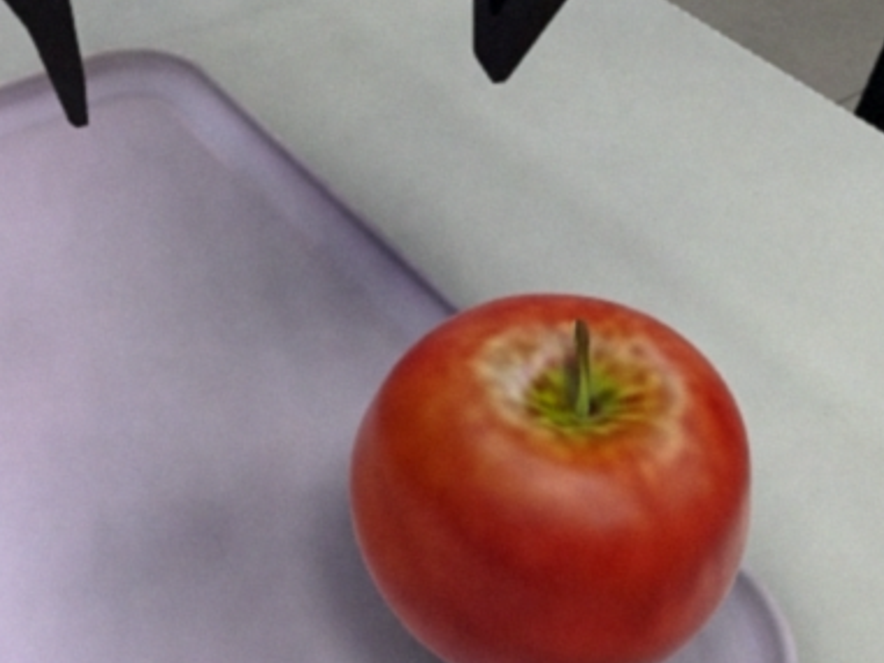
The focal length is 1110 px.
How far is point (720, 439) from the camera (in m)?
0.214
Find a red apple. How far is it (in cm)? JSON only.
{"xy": [560, 529], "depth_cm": 19.7}
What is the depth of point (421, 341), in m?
0.237
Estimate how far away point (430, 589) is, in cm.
21.0
